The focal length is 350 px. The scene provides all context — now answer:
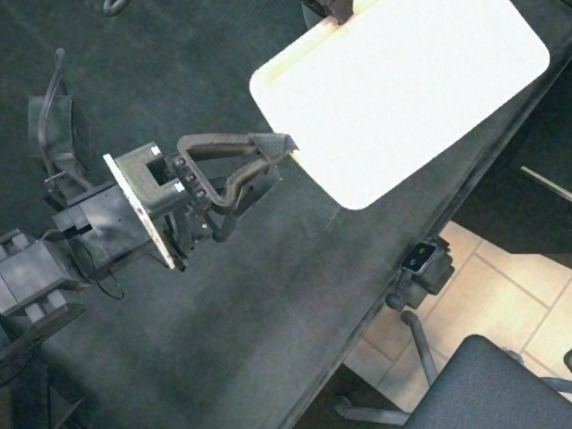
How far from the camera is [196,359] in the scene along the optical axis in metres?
0.45

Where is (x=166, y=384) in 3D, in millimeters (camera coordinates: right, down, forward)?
(-151, 215, 443)

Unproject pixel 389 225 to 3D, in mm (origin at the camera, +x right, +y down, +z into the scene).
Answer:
(136, 15, 464)

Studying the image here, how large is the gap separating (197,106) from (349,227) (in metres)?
0.27

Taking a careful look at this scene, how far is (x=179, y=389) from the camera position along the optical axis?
442mm

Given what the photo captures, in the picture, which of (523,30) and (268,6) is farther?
(268,6)

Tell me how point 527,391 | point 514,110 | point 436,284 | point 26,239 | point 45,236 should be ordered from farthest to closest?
point 527,391 → point 514,110 → point 436,284 → point 45,236 → point 26,239

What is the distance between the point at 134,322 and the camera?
0.45 meters

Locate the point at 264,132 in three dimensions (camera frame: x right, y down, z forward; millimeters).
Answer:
(-29, -112, 479)

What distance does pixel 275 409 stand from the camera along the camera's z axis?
0.44 m

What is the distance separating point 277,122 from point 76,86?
36.0 cm

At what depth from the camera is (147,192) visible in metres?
0.18

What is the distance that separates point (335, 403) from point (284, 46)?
1.05m

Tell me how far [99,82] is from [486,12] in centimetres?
46.7

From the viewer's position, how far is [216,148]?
0.757 ft

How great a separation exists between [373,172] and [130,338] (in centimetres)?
36.8

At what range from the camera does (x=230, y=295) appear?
455mm

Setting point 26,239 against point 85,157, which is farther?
point 85,157

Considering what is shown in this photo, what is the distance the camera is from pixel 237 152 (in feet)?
0.80

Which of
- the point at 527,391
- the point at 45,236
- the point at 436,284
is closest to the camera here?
the point at 45,236

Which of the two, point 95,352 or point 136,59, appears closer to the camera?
point 95,352

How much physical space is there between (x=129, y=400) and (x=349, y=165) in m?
0.40

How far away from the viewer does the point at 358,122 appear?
11.73 inches
